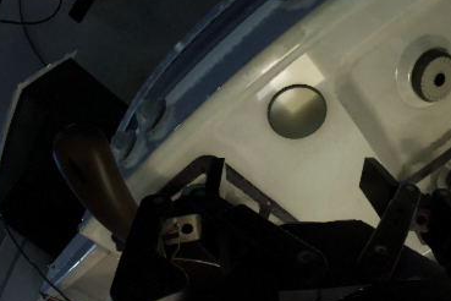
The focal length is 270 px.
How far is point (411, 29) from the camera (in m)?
0.25
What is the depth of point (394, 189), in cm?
12.5
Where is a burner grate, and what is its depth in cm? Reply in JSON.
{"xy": [268, 204], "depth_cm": 36.7}
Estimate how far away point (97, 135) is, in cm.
14.8
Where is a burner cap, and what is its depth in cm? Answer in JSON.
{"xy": [300, 103], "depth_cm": 27.8}
